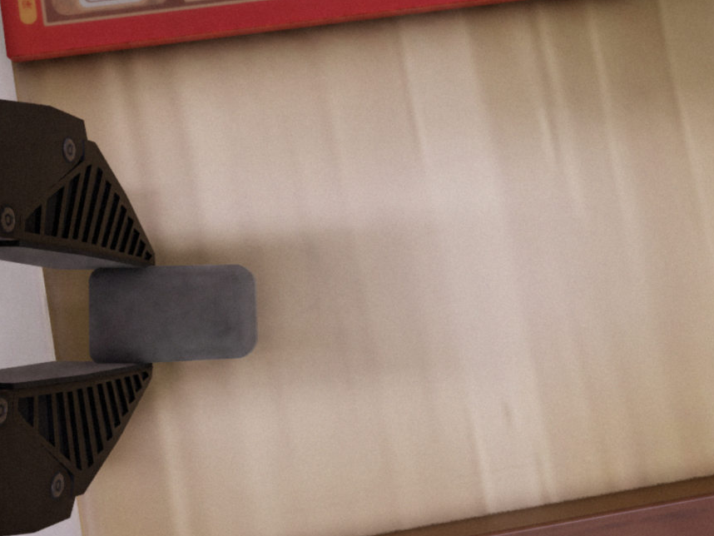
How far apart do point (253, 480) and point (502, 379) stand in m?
0.087

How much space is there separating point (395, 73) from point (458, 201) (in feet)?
0.157

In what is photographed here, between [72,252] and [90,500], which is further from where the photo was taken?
[90,500]

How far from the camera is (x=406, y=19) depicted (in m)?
0.258

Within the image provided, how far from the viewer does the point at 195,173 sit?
25.4 cm

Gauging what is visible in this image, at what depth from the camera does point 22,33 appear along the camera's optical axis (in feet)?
0.813

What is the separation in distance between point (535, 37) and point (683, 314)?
0.105 m

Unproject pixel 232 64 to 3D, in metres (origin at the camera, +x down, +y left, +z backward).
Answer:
(-0.068, 0.041, -0.256)

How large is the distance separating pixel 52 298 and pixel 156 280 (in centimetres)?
6.9

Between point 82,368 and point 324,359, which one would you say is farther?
point 324,359

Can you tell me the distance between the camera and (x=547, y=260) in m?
0.256

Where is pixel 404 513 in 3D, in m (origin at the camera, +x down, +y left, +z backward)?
(0.079, -0.015, -0.251)

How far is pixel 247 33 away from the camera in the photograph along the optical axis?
0.255 metres

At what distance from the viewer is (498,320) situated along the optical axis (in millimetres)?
255

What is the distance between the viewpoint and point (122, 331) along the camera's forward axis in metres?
0.199

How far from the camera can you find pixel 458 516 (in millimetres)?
251
